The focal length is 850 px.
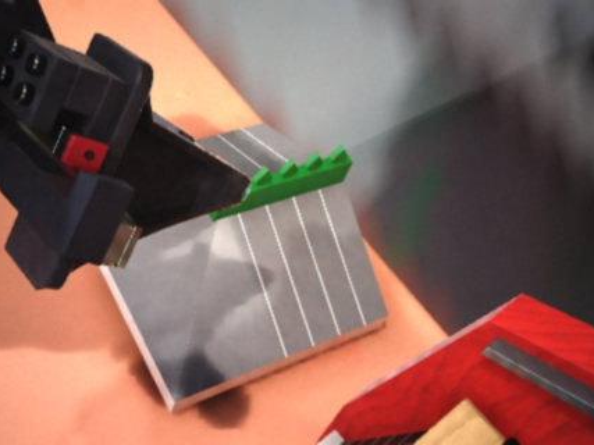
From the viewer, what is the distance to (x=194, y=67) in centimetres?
47.2

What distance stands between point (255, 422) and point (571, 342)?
190 millimetres

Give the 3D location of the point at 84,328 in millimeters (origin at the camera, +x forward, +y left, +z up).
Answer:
(362, 91, -46)

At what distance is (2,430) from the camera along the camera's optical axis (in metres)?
0.33

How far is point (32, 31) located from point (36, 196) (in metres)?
0.10

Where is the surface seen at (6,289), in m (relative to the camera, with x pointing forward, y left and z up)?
(0.363, 0.125, -0.029)

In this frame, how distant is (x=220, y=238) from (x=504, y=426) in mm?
171

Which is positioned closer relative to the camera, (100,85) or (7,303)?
(100,85)

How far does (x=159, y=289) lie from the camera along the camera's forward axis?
1.161 ft

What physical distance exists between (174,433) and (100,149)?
185mm

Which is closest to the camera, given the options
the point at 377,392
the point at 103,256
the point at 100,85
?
the point at 103,256

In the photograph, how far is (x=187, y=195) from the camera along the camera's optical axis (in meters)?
0.26

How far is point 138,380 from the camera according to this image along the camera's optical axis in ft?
1.16

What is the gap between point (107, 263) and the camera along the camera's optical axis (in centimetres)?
16.8

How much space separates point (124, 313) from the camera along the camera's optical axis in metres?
0.36

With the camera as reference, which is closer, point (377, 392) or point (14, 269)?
point (377, 392)

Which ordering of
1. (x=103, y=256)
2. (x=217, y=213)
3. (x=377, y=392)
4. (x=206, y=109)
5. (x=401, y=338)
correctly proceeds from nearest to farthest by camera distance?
(x=103, y=256), (x=377, y=392), (x=217, y=213), (x=401, y=338), (x=206, y=109)

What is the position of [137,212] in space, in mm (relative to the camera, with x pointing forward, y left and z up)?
(246, 47, 3)

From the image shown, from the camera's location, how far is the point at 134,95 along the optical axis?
7.60 inches

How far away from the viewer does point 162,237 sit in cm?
36.2

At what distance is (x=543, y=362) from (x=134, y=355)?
0.21 metres

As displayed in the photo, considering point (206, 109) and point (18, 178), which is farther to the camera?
point (206, 109)

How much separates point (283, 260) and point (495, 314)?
6.79 inches
